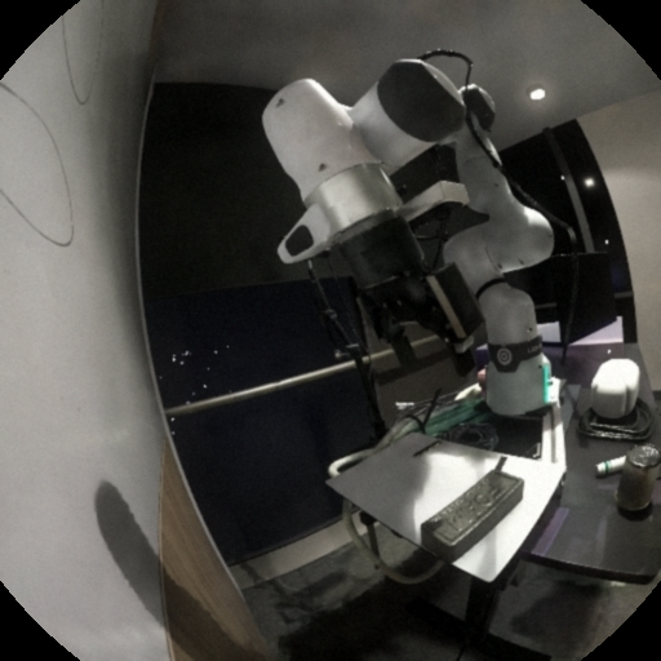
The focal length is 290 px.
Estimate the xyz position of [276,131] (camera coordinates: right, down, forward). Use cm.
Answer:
(-5.1, -19.1, 22.4)

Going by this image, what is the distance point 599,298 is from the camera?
593 mm

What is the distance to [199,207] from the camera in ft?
3.391

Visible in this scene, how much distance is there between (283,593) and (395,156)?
1.521 m

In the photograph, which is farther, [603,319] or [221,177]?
[221,177]

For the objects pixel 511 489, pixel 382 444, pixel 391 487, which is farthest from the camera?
pixel 382 444

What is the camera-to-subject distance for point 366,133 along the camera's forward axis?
25.0cm

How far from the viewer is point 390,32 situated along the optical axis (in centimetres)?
87.1

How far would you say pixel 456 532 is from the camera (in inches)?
8.20

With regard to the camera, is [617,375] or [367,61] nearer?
[617,375]

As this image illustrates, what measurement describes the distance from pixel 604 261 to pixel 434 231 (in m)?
1.283

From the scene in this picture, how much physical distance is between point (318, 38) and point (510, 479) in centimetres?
177.8

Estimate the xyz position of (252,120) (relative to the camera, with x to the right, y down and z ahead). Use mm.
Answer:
(-407, -1094, 1170)

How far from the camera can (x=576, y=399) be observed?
1.580 ft

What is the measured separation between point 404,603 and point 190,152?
211.9 cm

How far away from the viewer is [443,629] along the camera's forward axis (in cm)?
51.1

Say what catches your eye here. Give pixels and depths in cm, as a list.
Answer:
- black cable coil (622,438): 27.9 cm
- white rounded block (615,384): 33.9 cm
- dark grey block (457,535): 20.4 cm
- metal container (626,460): 18.6 cm
- flat white board (439,479): 33.9 cm

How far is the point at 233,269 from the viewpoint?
1098 millimetres
